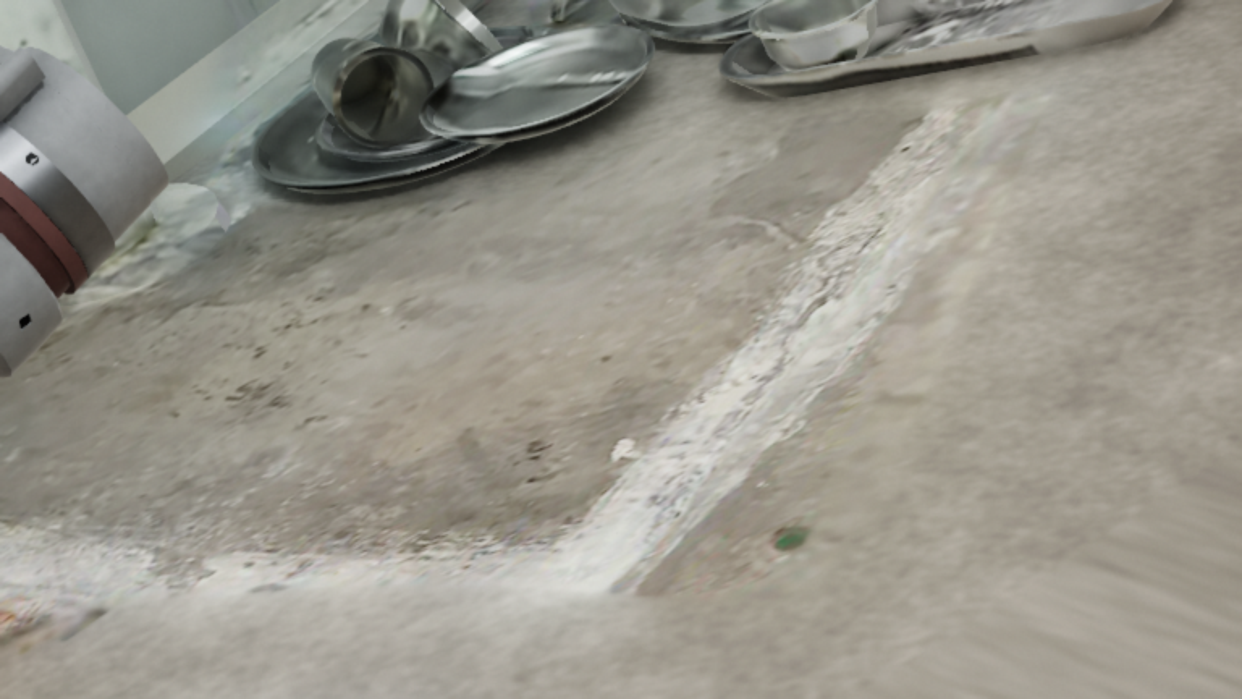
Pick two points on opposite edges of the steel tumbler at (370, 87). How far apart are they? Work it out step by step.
Physical size ≈ 6.8 cm
Edge pixels: (356, 142), (381, 45)
Size in the image = √((381 − 356)² + (142 − 45)²) = 100 px
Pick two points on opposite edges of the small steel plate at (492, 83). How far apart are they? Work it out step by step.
Physical size ≈ 16.3 cm
Edge pixels: (422, 124), (654, 47)
Size in the image = √((654 − 422)² + (124 − 47)²) = 244 px
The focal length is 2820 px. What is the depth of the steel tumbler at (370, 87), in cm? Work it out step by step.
Distance = focal length × physical size / size in the image = 2820 × 6.8 / 100 = 191.8 cm
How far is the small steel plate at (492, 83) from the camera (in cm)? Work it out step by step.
Distance = focal length × physical size / size in the image = 2820 × 16.3 / 244 = 188.4 cm
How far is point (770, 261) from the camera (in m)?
1.614
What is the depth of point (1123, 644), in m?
1.184
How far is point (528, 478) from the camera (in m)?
1.450
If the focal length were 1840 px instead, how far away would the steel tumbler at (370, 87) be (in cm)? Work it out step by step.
Distance = focal length × physical size / size in the image = 1840 × 6.8 / 100 = 125.1 cm
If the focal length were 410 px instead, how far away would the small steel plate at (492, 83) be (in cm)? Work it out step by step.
Distance = focal length × physical size / size in the image = 410 × 16.3 / 244 = 27.4 cm
